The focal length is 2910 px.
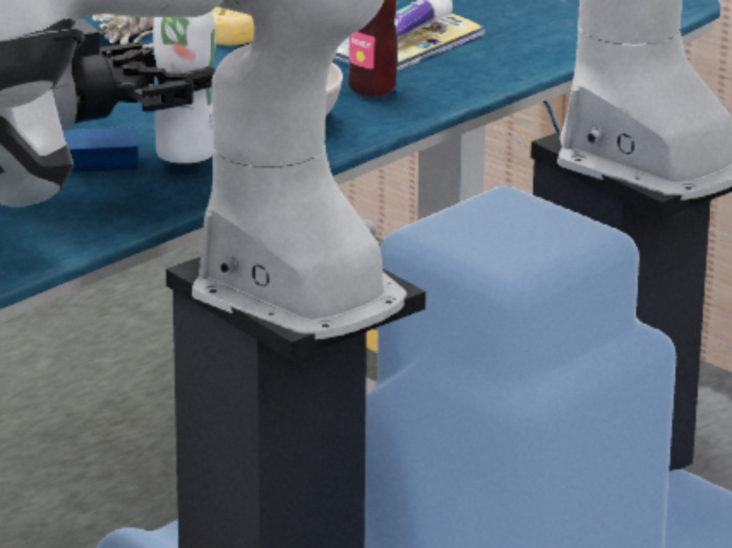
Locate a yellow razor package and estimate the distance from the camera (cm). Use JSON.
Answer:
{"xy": [456, 28], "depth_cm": 353.0}

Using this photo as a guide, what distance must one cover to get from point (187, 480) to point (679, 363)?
2.030ft

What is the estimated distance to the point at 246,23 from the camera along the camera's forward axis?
3.489 meters

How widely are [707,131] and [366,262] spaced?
18.79 inches

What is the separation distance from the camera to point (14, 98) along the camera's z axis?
2535 mm

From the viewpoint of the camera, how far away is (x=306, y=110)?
2.804m

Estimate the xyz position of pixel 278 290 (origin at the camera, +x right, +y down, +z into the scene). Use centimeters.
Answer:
(-8.5, 1.6, 282.9)

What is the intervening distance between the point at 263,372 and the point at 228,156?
0.718 ft

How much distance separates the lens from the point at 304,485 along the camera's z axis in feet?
9.753

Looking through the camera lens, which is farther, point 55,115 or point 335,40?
point 55,115

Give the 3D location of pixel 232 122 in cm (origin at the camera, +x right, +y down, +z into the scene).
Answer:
(-12.9, -14.7, 280.9)

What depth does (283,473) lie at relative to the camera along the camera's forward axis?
2946 mm

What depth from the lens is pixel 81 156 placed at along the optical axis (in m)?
3.158

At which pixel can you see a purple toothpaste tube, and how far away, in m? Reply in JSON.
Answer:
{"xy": [420, 9], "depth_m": 3.488}

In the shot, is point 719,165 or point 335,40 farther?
point 719,165

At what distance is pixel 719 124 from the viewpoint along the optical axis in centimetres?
312.1

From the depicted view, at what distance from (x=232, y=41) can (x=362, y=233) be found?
70.5 centimetres

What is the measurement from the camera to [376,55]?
333.1 centimetres
